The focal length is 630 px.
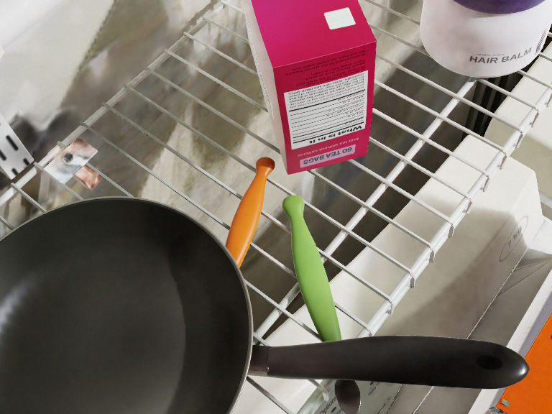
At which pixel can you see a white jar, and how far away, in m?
(451, 34), 0.489 m

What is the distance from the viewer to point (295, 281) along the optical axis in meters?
1.329

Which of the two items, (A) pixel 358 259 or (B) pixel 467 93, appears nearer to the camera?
(A) pixel 358 259

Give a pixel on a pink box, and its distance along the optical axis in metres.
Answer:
(333,113), 0.433 metres

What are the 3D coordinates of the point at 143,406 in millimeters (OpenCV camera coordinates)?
(-86, 129, 410)

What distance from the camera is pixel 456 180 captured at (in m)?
0.748

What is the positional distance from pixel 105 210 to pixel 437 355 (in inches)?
9.75

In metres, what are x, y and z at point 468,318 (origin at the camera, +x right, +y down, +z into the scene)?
(0.218, 0.126, 0.718)

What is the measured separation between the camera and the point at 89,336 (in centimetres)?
43.6

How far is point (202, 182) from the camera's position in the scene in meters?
0.807

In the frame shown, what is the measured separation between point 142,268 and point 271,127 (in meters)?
0.452

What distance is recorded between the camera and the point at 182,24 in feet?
2.023

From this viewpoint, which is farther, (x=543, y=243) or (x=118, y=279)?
(x=543, y=243)

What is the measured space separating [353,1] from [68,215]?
24.5cm

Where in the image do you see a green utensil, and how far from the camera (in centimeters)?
[320, 308], 42.5 centimeters

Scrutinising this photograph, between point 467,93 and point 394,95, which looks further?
point 467,93

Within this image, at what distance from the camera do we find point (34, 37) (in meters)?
0.491

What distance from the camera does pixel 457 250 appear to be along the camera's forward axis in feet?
2.295

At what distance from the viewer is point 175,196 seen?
2.540 ft

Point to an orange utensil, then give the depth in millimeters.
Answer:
(242, 233), 457 millimeters

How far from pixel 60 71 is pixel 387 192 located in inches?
42.80
